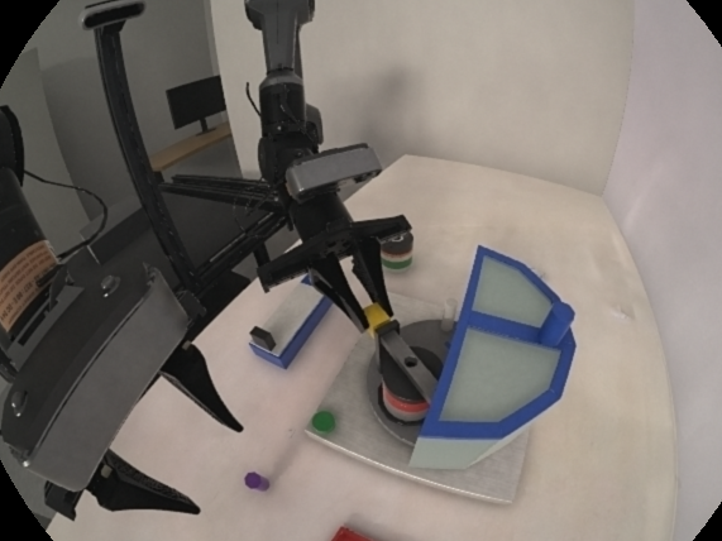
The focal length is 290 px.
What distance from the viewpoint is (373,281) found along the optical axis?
259mm

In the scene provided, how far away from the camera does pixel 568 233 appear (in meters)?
0.498

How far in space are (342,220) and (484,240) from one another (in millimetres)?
344

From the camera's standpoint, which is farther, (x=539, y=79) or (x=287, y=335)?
(x=539, y=79)

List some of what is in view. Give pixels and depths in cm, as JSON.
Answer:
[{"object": "rectangular block", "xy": [278, 349], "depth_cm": 31.4}, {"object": "jar", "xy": [401, 264], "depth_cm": 42.6}, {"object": "mill cover", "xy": [495, 325], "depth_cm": 19.3}, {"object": "bar", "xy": [401, 359], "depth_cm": 22.1}]

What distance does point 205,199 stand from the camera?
77.9 cm

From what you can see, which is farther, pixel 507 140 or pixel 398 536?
pixel 507 140

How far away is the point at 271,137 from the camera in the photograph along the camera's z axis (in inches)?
11.63

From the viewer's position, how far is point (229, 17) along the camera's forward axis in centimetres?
75.8

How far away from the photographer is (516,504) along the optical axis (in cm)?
17.7

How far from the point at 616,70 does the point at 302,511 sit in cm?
106.4

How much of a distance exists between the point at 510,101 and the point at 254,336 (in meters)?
0.827

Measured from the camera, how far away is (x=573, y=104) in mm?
533

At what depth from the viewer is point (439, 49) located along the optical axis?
620mm

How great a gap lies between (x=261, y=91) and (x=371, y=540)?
47.7cm

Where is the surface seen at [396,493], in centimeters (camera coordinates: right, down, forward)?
(3.1, 20.7, 20.8)

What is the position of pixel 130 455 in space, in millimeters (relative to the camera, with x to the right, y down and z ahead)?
(-291, 228, 222)

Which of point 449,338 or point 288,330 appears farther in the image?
point 288,330
